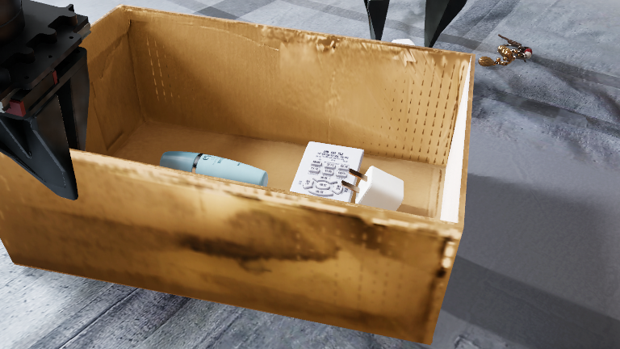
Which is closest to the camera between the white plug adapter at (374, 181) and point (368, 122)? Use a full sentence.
Depth-wise, of the white plug adapter at (374, 181) and point (368, 122), the nearer is the white plug adapter at (374, 181).
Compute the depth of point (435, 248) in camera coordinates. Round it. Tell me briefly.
Along the camera's viewing axis, point (435, 248) is 33 centimeters out.
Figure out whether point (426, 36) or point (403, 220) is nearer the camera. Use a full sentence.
Of point (403, 220) and point (426, 36), nearest the camera position is point (403, 220).
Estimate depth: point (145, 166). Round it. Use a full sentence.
From where the picture was taken, point (145, 166) is about 34 centimeters away.
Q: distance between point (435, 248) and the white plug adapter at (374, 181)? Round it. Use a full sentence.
Taking depth into account, point (435, 248) and the white plug adapter at (374, 181) are 15 centimeters apart.
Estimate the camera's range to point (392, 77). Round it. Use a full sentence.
Seen from the camera, point (392, 77) lies at a depth of 51 centimeters.
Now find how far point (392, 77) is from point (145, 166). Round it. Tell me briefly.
Point (145, 166) and point (392, 77) are 24 centimeters apart.
